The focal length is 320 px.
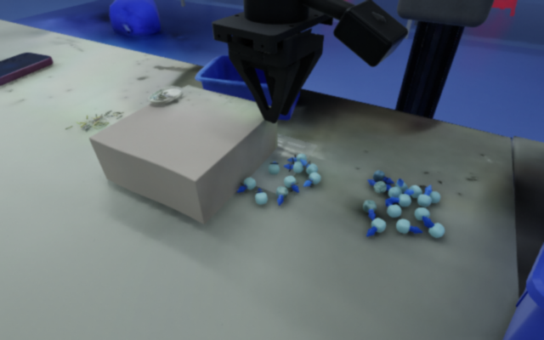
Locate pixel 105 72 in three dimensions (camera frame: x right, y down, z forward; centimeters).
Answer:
(-31.7, -18.6, 61.6)

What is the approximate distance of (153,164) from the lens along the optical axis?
0.303 metres

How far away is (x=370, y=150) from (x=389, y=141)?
0.037 m

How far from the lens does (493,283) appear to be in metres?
0.266

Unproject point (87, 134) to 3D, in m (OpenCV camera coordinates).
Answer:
(-0.255, -0.049, 0.447)

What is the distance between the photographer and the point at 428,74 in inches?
32.54

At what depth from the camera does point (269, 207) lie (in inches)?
13.20

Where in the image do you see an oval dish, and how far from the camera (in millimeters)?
(171,91), 413 millimeters

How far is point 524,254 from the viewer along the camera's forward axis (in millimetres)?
287

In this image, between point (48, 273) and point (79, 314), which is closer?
point (79, 314)

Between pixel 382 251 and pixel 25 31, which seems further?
pixel 25 31

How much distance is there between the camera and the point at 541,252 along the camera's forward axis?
17.4 centimetres

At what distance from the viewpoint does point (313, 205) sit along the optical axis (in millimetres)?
337

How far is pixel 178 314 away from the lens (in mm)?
249

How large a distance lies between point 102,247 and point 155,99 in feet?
0.602

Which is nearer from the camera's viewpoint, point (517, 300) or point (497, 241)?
point (517, 300)

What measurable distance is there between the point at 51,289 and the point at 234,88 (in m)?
0.313

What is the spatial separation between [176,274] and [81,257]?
9.2 centimetres

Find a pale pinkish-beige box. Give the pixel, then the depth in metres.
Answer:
[171, 161], 0.303 metres

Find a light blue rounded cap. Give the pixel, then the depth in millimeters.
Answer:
(406, 227), 301 millimeters

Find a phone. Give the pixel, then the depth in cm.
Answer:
[19, 69], 59.7 cm
